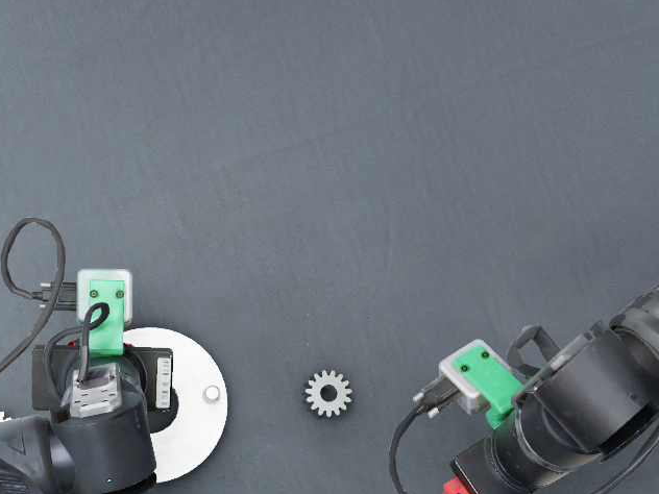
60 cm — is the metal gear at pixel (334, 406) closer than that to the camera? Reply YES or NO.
NO

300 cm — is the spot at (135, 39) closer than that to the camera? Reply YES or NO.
YES

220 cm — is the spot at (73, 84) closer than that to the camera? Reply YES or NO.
YES

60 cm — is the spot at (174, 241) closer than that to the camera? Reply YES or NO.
NO

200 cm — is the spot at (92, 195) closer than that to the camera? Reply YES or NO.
YES

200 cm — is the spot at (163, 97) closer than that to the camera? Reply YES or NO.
YES

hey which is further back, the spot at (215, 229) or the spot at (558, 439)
The spot at (215, 229) is the farther one.

